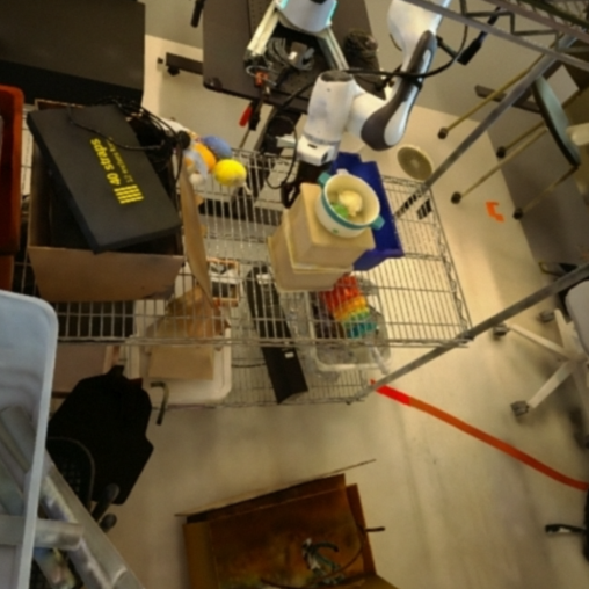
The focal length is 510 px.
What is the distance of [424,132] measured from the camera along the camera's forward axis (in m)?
2.908

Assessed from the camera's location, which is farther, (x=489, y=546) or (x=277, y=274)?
(x=489, y=546)

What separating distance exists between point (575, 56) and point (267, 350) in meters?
2.055

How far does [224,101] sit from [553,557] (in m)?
2.422

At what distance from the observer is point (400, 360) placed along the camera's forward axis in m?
2.147

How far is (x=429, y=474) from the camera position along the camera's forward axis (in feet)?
6.456

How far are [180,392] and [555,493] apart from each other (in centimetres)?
171.1

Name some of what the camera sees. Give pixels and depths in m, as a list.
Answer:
- black case (133,202): 0.866 m
- beige box (318,255): 1.089 m
- long black box (281,361): 1.655 m

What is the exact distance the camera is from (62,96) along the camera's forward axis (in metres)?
1.956

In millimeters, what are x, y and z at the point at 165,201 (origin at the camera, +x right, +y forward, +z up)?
(-225, 899, 164)

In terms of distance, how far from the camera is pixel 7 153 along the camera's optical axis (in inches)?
41.25

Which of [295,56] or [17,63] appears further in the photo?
[17,63]

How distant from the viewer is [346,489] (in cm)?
156.4

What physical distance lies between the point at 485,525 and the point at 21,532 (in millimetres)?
1765

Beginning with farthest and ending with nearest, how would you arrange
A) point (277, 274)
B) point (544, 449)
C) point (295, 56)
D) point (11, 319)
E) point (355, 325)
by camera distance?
point (544, 449) > point (355, 325) > point (295, 56) > point (277, 274) > point (11, 319)

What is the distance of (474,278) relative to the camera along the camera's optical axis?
2540 mm

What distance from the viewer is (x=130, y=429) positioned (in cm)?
128.1

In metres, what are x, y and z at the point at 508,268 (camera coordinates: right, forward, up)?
(1.151, 2.678, 0.141)
